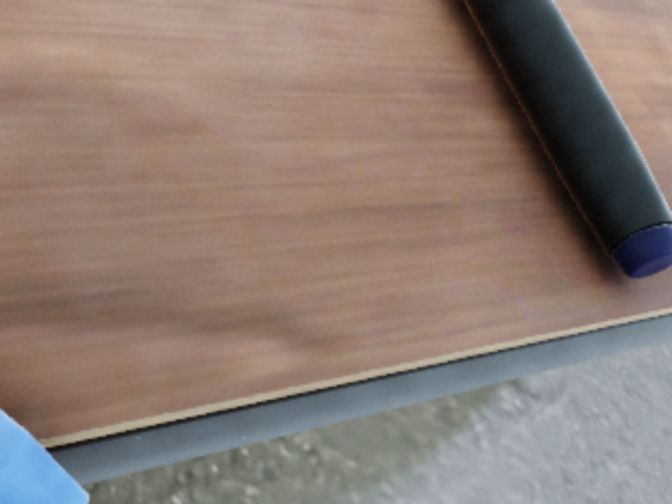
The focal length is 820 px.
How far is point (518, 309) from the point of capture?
13.4 centimetres

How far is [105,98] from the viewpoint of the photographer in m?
0.110

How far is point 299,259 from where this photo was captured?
113mm

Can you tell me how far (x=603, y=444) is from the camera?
4.630ft

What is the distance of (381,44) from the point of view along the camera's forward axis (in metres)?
0.158

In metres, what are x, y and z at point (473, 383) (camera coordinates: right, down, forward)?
(0.020, 0.022, 0.139)

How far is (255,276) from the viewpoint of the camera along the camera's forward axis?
0.106 meters

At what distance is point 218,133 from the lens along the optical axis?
11.9 cm

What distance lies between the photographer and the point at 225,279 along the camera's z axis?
103mm

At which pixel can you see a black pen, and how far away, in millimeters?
(614, 213), 151 millimeters

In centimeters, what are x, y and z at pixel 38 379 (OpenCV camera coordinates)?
(-3.1, 1.3, 7.9)

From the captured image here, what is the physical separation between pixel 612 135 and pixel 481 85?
0.025m
